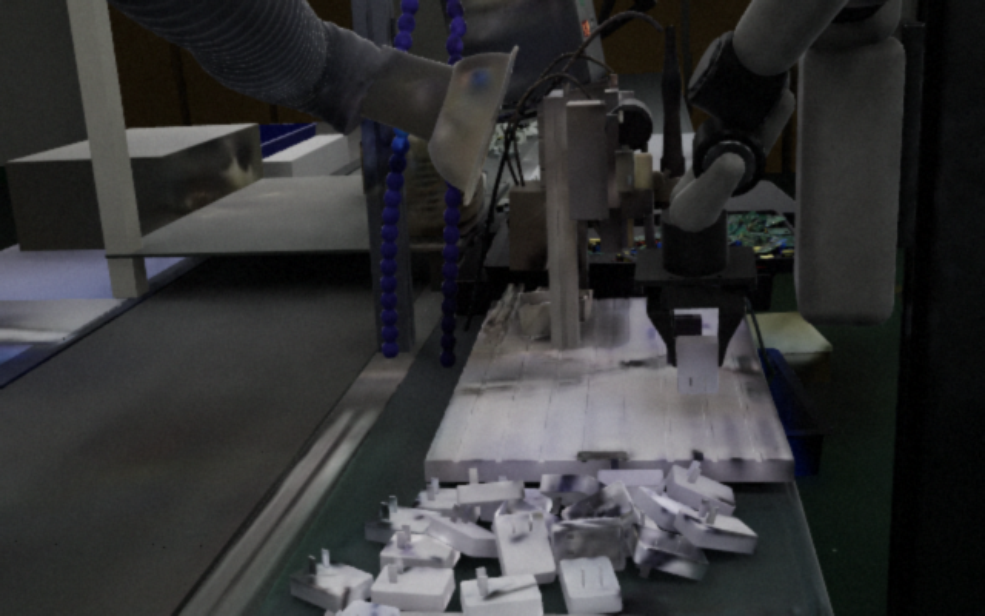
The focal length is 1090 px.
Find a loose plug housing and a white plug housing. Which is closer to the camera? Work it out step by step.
Loose plug housing: pixel (528, 541), depth ≈ 80.2 cm
White plug housing: pixel (705, 358), depth ≈ 98.0 cm
Comparison: 80.2 < 98.0
Closer to the camera: loose plug housing
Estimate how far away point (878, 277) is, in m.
1.082
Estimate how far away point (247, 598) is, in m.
0.793
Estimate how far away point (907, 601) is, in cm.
121.4
